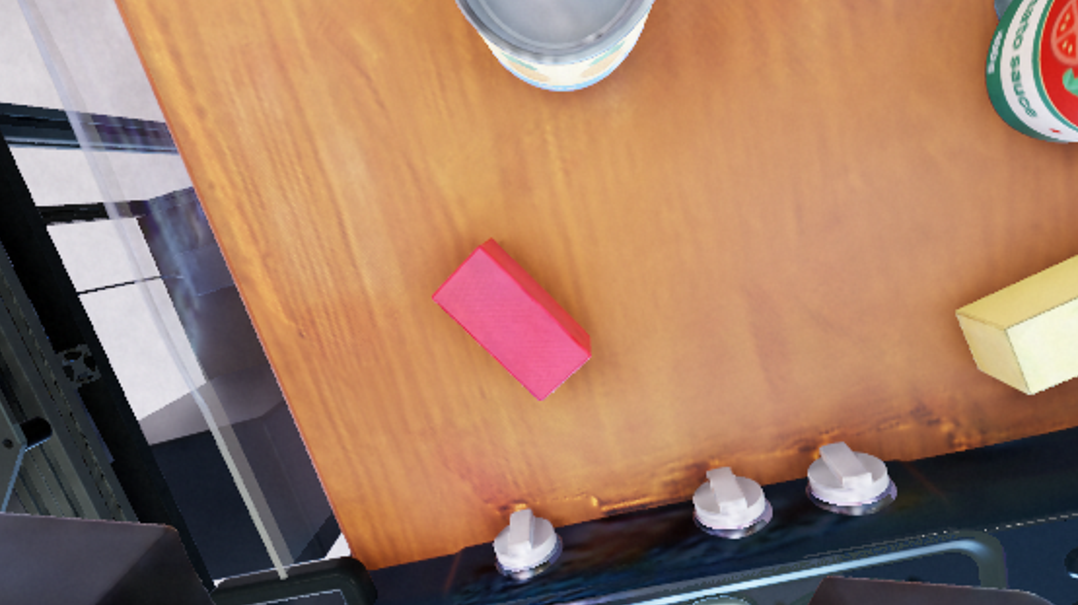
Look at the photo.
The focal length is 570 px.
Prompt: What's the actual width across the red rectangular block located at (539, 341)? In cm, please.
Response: I'd say 3.4cm.

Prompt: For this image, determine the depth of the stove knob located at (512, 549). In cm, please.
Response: Roughly 25.0cm.

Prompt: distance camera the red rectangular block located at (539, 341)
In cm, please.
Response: Looks like 22.3cm.

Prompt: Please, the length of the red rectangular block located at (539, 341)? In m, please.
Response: Around 0.061m, longest side.

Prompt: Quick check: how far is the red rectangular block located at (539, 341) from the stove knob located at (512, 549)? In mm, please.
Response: Around 95mm, point to point.

